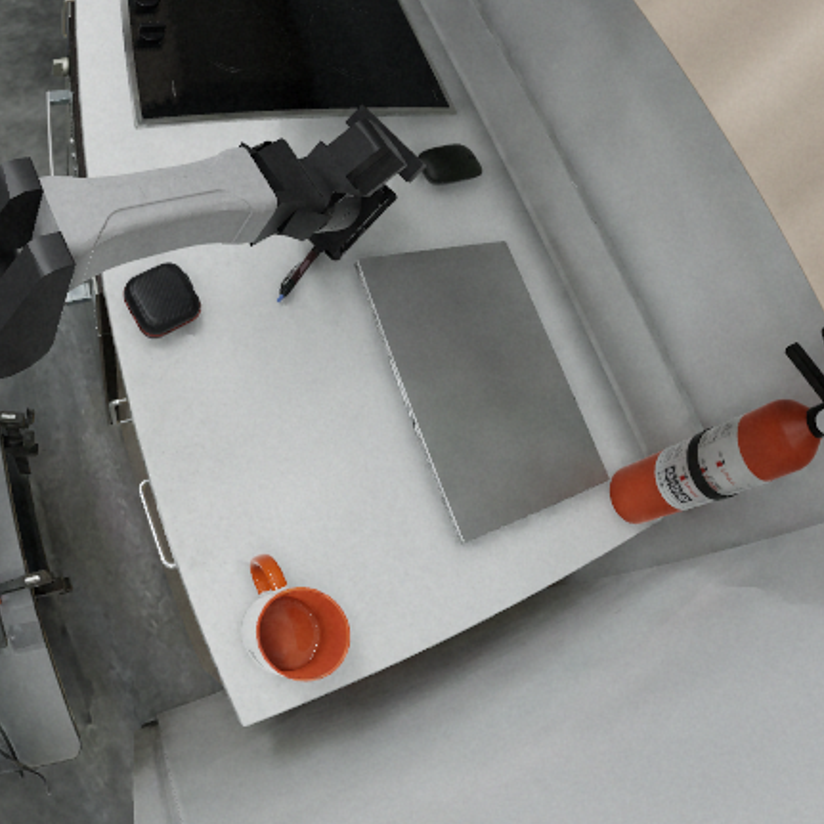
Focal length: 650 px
* **the silver laptop @ (520, 400) vs the red fire extinguisher @ (758, 438) nearer camera:** The red fire extinguisher.
* **the silver laptop @ (520, 400) maximum length:** 35 centimeters.
* **depth at the black computer mouse @ (455, 163):** 91 centimeters.
* **distance between the black computer mouse @ (455, 163) and the red fire extinguisher @ (758, 438):** 55 centimeters.
